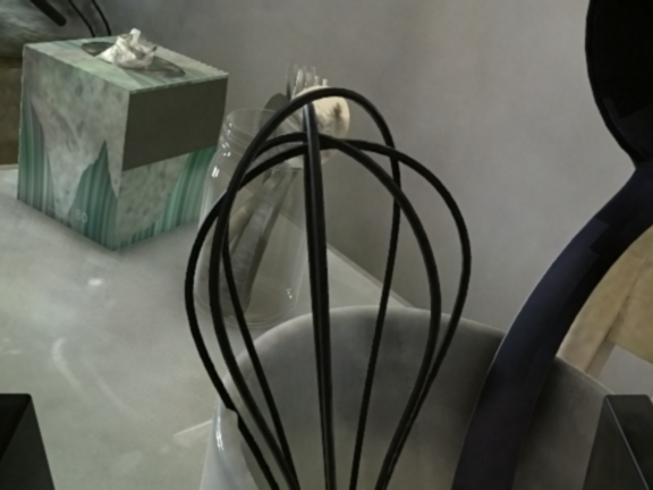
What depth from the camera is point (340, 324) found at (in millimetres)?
230

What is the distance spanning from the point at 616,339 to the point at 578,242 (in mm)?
351

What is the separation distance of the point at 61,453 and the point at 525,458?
26.1cm

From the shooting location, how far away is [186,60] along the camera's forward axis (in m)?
0.642

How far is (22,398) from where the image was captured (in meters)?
0.117

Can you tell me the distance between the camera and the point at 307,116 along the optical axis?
6.08 inches

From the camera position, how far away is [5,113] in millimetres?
1191

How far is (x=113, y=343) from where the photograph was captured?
0.500 meters

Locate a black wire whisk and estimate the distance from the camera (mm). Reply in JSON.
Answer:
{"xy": [418, 396], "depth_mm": 170}

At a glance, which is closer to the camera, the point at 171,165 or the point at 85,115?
the point at 85,115

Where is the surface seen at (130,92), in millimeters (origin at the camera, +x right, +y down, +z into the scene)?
(-136, -106, 547)

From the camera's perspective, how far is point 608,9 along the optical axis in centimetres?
23.6

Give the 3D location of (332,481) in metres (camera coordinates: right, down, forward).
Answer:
(0.001, 0.053, 0.178)

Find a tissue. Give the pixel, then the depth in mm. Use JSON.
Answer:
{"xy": [127, 51], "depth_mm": 595}

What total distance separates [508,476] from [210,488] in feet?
0.308

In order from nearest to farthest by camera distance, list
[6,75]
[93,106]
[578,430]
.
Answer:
[578,430]
[93,106]
[6,75]

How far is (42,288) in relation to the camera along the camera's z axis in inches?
21.16

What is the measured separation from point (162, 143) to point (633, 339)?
368mm

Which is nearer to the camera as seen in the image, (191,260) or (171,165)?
(191,260)
